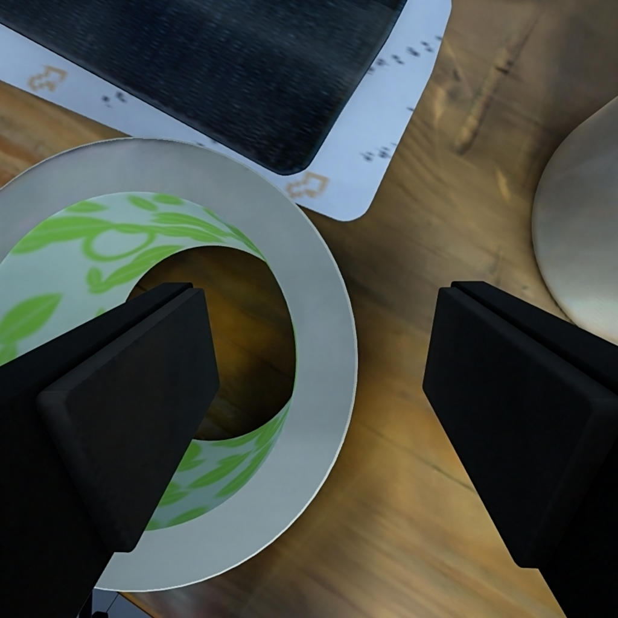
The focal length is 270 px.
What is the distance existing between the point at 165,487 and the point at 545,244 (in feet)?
0.433

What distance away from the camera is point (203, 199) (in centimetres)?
6.4

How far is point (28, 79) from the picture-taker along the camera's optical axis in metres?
0.115

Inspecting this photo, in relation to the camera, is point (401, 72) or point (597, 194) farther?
point (401, 72)

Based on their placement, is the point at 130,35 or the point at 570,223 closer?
the point at 570,223

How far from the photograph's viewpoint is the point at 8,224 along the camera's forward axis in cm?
6.6

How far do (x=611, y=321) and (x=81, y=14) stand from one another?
0.231 metres

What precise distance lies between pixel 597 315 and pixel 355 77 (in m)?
0.122

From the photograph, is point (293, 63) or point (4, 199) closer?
point (4, 199)

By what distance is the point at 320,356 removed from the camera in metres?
0.061

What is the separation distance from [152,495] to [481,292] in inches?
2.56

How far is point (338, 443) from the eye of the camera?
0.061 m

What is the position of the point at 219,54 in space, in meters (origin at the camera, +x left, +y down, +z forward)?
(0.036, -0.103, 0.110)

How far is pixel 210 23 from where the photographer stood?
0.111m

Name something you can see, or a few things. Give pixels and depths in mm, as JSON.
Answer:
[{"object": "white printed sheet", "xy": [407, 54], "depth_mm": 108}]

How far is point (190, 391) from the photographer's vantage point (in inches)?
2.13

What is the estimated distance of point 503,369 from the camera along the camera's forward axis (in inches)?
1.49

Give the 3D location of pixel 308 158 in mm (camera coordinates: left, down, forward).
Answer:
(0, -59, 107)
